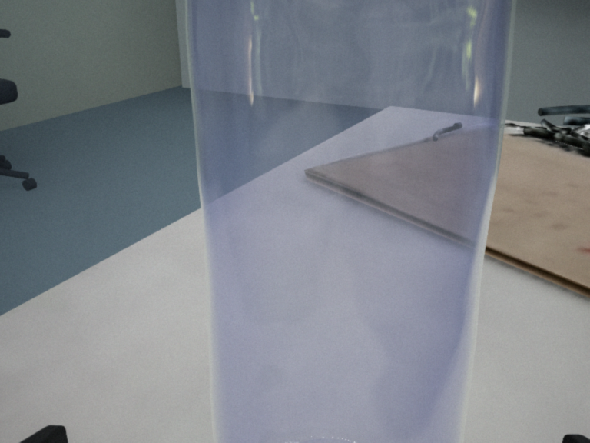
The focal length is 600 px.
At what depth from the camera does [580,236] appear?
431 mm

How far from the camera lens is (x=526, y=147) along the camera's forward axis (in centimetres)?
64.0

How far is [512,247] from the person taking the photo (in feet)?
1.35

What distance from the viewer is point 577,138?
0.63 meters

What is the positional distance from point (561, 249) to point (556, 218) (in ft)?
0.20

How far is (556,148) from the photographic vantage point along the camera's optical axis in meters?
0.64

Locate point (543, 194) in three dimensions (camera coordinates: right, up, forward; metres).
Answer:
(0.210, 0.022, 0.509)

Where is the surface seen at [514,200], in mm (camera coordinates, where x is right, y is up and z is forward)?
(181, 17, 497)

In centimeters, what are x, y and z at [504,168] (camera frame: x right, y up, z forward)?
(20.1, 5.1, 57.6)

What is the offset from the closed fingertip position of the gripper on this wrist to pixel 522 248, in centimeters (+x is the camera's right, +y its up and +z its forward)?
(15.2, 2.4, 29.9)

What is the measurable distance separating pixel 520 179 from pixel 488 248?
0.529 ft

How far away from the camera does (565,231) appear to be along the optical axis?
43.8 cm

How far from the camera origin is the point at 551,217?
1.521 ft

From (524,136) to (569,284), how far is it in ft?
1.14

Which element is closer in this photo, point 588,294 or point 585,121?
point 588,294

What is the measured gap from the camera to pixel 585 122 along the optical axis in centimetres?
70.4

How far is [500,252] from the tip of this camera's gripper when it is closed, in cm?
32.6

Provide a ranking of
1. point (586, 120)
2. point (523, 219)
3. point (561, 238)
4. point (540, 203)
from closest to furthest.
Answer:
point (561, 238) < point (523, 219) < point (540, 203) < point (586, 120)

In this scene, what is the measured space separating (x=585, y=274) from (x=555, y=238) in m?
0.05

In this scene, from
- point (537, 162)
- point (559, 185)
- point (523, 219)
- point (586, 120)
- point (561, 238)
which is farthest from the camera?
point (586, 120)

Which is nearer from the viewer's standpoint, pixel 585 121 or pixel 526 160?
pixel 526 160

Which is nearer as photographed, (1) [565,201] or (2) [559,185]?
(1) [565,201]

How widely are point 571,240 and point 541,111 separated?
1.049ft

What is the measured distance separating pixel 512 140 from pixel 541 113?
0.218ft

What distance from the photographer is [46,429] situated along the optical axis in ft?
0.35
